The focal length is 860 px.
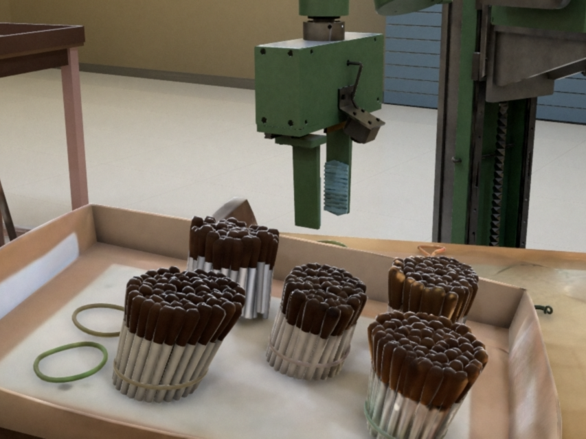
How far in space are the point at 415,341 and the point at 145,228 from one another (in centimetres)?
26.9

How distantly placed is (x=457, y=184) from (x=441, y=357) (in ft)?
3.26

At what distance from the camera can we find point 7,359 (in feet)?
1.60

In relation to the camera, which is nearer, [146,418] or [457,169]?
[146,418]

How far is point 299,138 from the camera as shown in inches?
28.52

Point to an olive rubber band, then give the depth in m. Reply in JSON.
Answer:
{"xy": [108, 304], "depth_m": 0.560}

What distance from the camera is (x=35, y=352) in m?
0.50

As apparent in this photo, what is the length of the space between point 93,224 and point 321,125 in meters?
0.20

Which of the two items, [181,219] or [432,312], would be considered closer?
[432,312]

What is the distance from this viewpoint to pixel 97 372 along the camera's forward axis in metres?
0.49

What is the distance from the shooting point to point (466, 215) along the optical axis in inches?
55.11

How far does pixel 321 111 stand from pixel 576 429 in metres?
0.34

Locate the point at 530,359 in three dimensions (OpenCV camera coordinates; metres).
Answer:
(0.148, 0.087, 0.532)

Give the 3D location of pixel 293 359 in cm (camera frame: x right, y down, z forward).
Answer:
(0.0, 8.2, 50.5)

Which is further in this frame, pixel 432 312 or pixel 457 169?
pixel 457 169

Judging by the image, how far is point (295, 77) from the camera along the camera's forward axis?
680 mm

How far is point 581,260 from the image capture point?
77.2 cm

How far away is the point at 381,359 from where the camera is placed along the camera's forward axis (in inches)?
17.72

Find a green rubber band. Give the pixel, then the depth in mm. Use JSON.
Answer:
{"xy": [47, 378], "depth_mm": 470}
